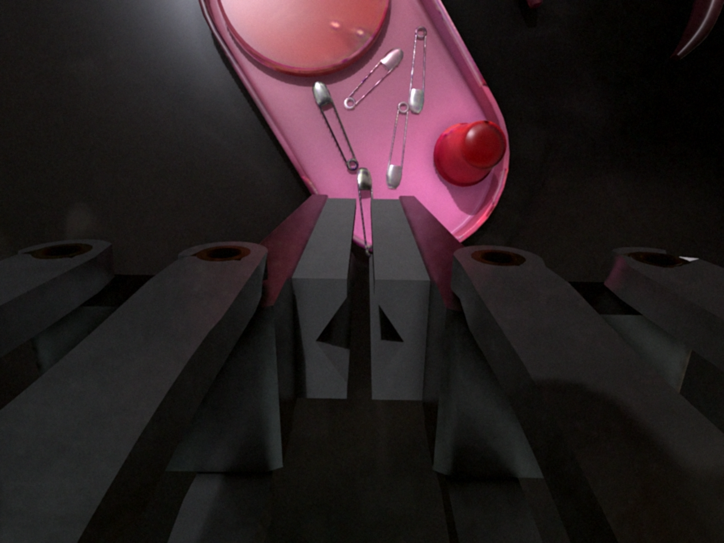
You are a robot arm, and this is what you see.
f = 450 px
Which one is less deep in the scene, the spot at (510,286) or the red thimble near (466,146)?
The spot at (510,286).

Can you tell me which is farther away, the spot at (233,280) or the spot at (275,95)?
The spot at (275,95).

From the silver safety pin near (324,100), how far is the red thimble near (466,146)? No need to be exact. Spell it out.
Five centimetres.

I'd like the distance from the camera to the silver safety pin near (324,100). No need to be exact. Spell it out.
Fourteen centimetres.

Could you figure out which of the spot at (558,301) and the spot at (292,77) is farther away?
The spot at (292,77).

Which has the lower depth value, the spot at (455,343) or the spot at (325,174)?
The spot at (455,343).

